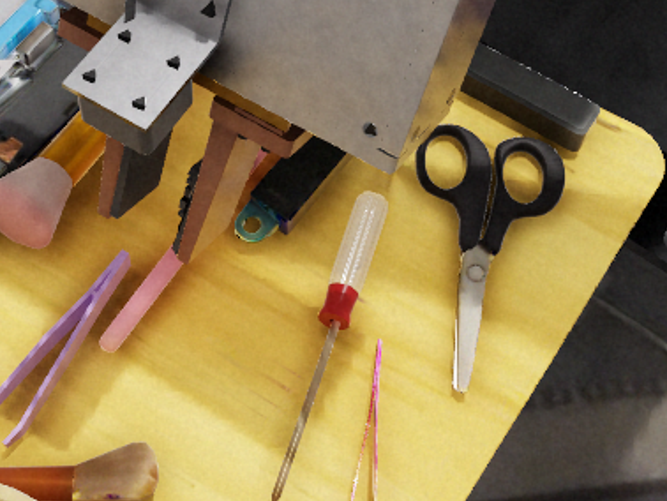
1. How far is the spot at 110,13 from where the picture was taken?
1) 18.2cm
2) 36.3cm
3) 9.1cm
2) 36.3cm
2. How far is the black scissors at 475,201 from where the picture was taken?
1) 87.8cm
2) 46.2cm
2) 46.2cm
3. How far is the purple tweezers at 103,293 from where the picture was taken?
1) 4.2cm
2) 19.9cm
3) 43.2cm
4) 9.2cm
3) 43.2cm
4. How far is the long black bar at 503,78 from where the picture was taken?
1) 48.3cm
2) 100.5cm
1) 48.3cm
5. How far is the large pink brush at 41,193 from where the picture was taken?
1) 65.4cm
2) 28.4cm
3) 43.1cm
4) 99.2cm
3) 43.1cm
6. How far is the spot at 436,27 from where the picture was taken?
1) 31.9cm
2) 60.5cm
1) 31.9cm
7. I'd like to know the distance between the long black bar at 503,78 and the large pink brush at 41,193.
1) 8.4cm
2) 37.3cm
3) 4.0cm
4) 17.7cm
4) 17.7cm
